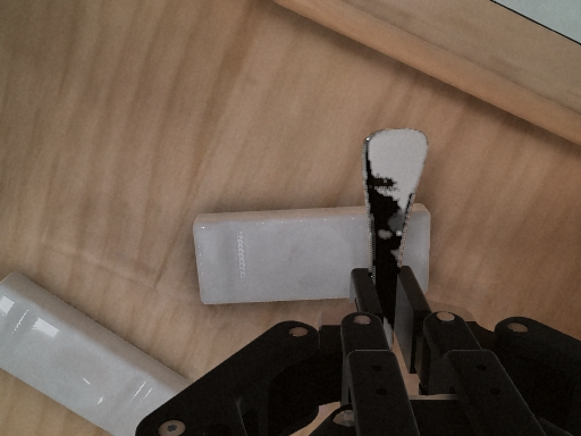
### Depth-wise, the silver knife seen at (390,201) or the white block seen at (242,260): which comes first?
The silver knife

### Depth-wise, the surface at (129,208) or the surface at (191,391): which comes first?
The surface at (191,391)

### How far would I have to move to get from the silver knife seen at (390,201) to the surface at (428,242) in a straight line? Roughly is fine.
6 cm

### Along the viewing direction, how far away is the surface at (448,214)? Roughly is fine.
25 cm

### How far away does the surface at (224,160) sit from the point where this was shot? Roughly is fine.
25 cm

### From the white block seen at (242,260), how far is the surface at (129,208)? Roughly is fine.
6 cm

### Tell me the distance between the surface at (224,160) and the surface at (448,214). Roughly is fine.
10 cm

### How much is the distance from the surface at (356,76) to the surface at (52,192)? Roughly is fine.
14 cm

